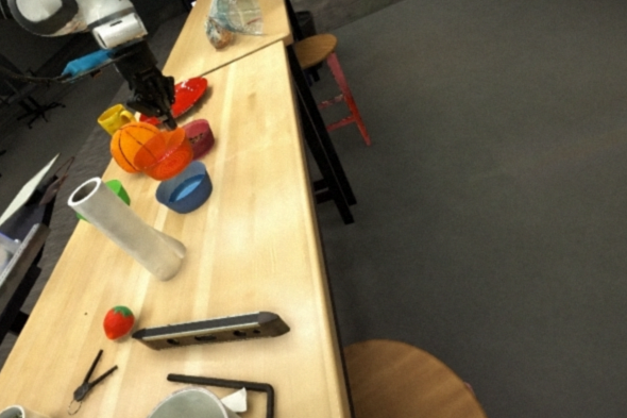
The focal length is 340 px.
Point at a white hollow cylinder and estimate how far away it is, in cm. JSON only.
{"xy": [168, 249], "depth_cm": 58.1}
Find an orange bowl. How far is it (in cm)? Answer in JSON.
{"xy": [176, 145], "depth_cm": 73.2}
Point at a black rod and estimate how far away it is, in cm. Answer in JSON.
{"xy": [270, 399], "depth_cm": 38.3}
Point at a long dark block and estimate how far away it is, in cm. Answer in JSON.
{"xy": [216, 327], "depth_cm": 43.6}
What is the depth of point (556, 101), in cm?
175.4
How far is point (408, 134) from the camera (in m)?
2.011
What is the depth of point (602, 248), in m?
1.229
